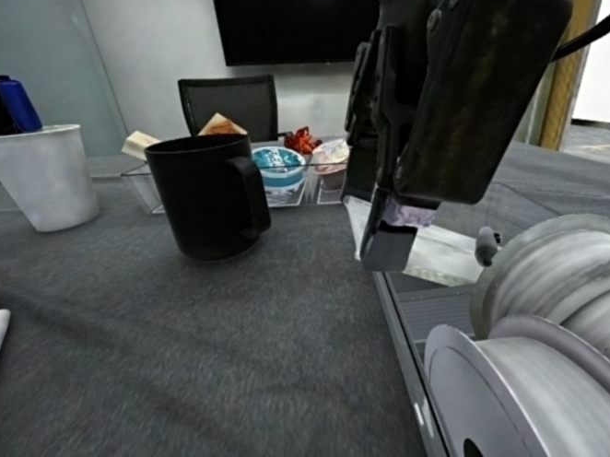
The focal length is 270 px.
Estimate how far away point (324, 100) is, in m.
1.902
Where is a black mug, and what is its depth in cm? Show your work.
Pixel: (205, 184)
Edges: (165, 210), (262, 179)
Size in the image = √((262 - 165)² + (210 - 179)²) = 102 px
Physical size ≈ 8.5 cm
Distance = focal length · physical size / size in the image = 270 · 8.5 / 102 = 22.5 cm
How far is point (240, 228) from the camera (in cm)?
23.5
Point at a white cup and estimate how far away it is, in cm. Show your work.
Pixel: (54, 166)
Edges: (31, 132), (54, 231)
Size in the image = √((54 - 31)² + (231 - 132)²) = 102 px
Physical size ≈ 11.6 cm
Distance = focal length · physical size / size in the image = 270 · 11.6 / 102 = 30.7 cm
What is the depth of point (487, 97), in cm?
7.0
